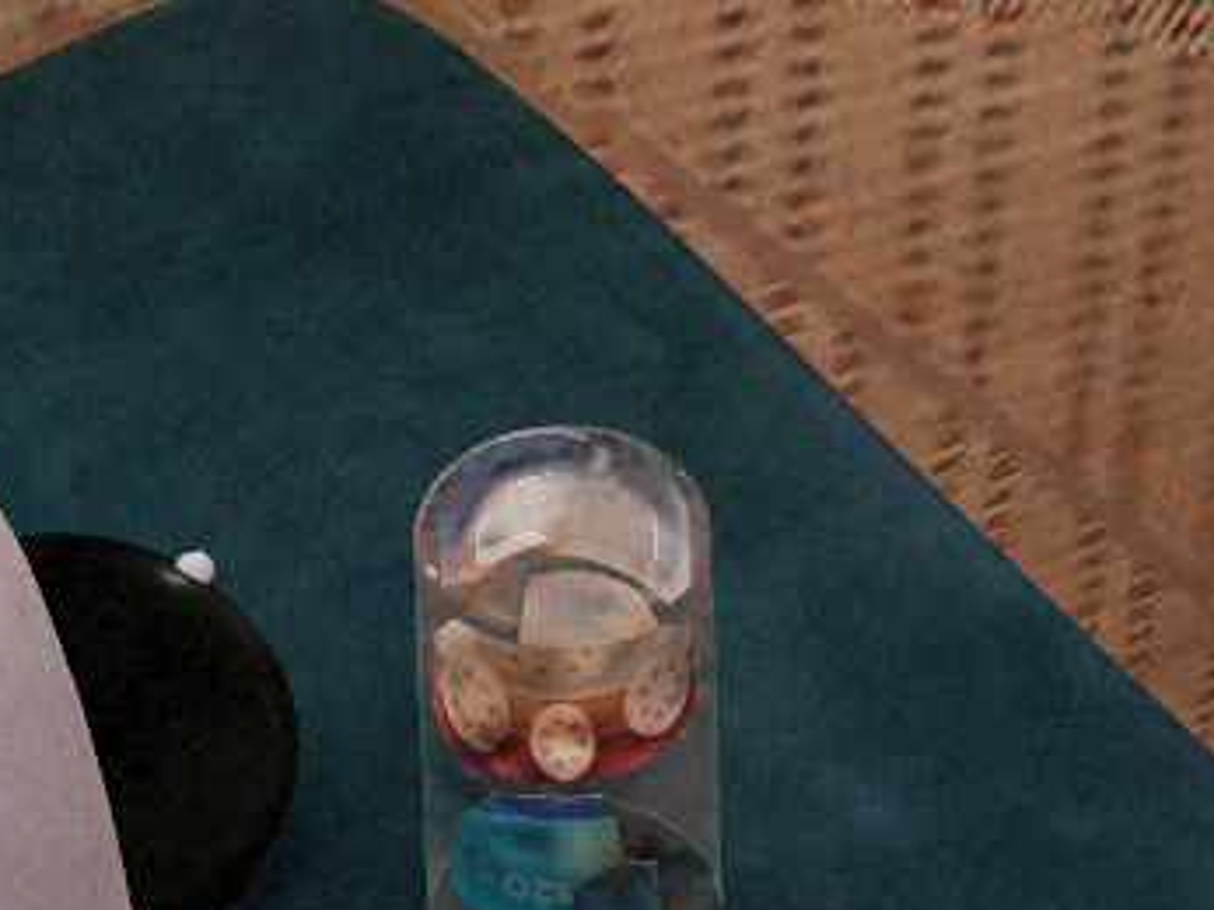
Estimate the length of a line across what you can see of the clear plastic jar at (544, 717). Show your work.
Physical size ≈ 5.5 cm
Endpoints: (419, 721), (717, 712)
Size in pixels = √((717 − 419)² + (721 − 712)²) = 298 px
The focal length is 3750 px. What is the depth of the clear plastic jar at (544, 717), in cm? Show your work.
Depth = focal length × physical size / size in pixels = 3750 × 5.5 / 298 = 69.2 cm
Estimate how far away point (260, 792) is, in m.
0.702
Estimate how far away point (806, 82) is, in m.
1.077
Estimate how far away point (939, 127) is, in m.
1.113
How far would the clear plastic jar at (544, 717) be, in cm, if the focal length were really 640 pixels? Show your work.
Depth = focal length × physical size / size in pixels = 640 × 5.5 / 298 = 11.8 cm
